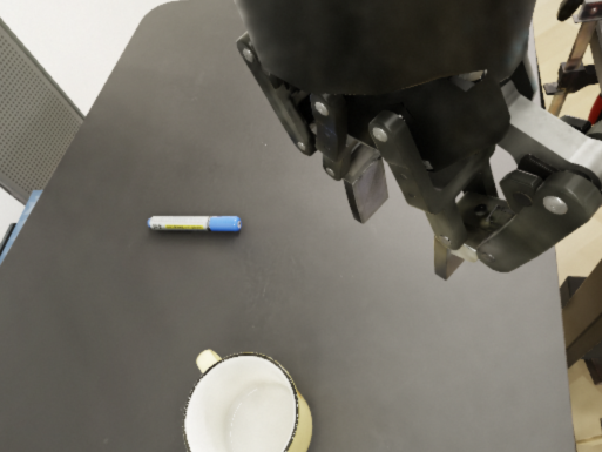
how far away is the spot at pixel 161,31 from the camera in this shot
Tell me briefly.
Measured from the camera, the spot at pixel 161,31 is 83.4cm away.

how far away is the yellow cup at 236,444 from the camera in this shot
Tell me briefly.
Measured from the camera, the yellow cup at 236,444 is 39.4cm away.

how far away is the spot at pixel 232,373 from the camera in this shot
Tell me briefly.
Measured from the camera, the spot at pixel 232,373 is 37.6cm away.

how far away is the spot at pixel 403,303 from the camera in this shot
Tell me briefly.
Measured from the camera, the spot at pixel 403,303 is 44.0cm away.

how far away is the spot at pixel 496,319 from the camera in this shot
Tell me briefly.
Measured from the camera, the spot at pixel 496,319 is 41.1cm away.

